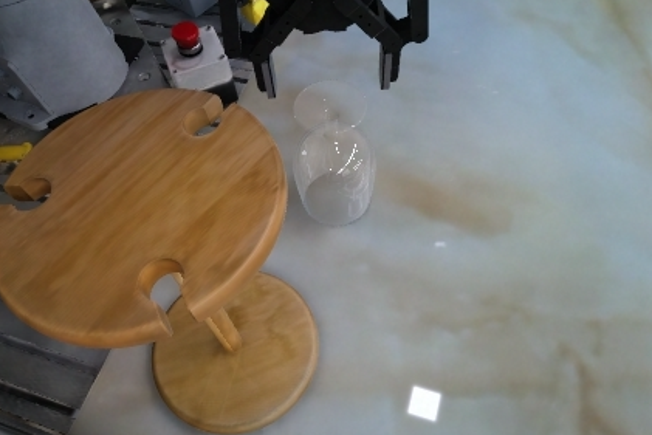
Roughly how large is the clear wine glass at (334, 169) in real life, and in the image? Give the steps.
Real size ≈ 14.9 cm
Endpoints: (334, 79), (334, 225)
Size in the image = 225 − 79 = 146 px
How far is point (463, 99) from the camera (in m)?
0.605
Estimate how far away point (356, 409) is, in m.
0.435
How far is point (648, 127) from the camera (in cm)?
56.1
